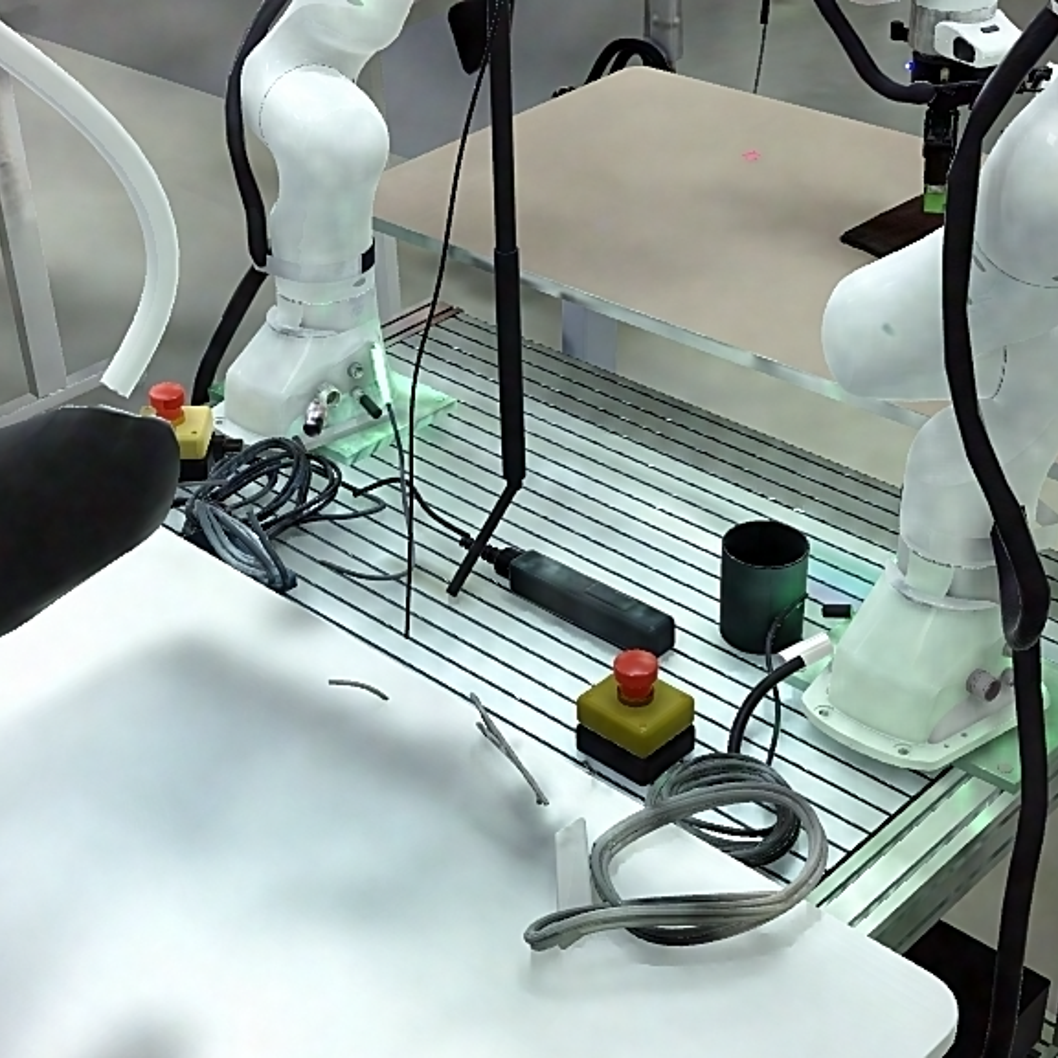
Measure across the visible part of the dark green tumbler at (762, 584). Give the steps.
Actual size ≈ 12.4 cm
Edges: (756, 653), (768, 520)
Size in the image = √((768 − 756)² + (653 − 520)²) = 134 px
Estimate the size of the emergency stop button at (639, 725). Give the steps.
Actual size ≈ 9.4 cm
Edges: (597, 683), (675, 762)
Size in the image = √((675 − 597)² + (762 − 683)²) = 111 px
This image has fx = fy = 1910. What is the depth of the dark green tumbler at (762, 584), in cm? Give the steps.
Depth = focal length × actual size / size in the image = 1910 × 12.4 / 134 = 176.7 cm
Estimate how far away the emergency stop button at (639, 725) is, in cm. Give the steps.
Depth = focal length × actual size / size in the image = 1910 × 9.4 / 111 = 161.7 cm
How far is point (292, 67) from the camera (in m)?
1.98
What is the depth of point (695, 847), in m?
1.39
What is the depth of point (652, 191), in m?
2.30
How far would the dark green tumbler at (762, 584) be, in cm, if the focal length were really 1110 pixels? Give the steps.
Depth = focal length × actual size / size in the image = 1110 × 12.4 / 134 = 102.7 cm
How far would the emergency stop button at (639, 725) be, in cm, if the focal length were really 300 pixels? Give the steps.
Depth = focal length × actual size / size in the image = 300 × 9.4 / 111 = 25.4 cm
